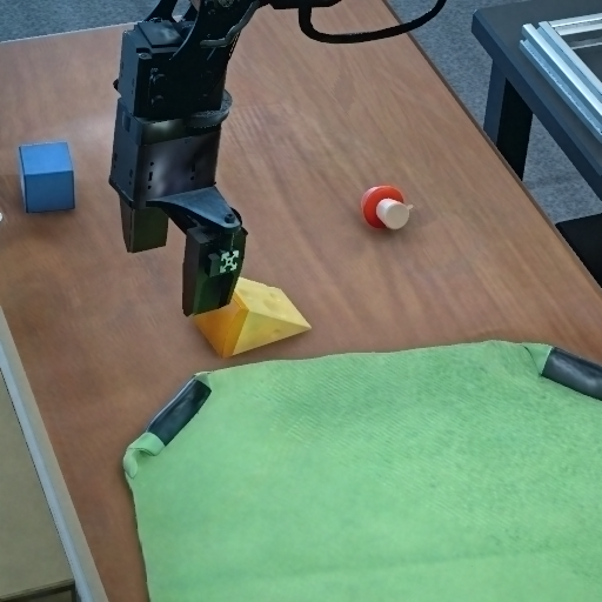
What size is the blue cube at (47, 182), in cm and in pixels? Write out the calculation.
Real span ≈ 4.0 cm
Opposite edges: (44, 143), (50, 211)
Span in pixels = √((50 − 44)² + (211 − 143)²) = 68 px
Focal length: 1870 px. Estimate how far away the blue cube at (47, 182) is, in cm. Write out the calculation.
Distance from the camera = focal length × real span / span in pixels = 1870 × 4.0 / 68 = 110.0 cm
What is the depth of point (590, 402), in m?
0.99
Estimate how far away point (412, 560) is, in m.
0.91
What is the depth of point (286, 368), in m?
1.00
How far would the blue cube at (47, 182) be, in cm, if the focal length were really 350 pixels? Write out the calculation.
Distance from the camera = focal length × real span / span in pixels = 350 × 4.0 / 68 = 20.6 cm
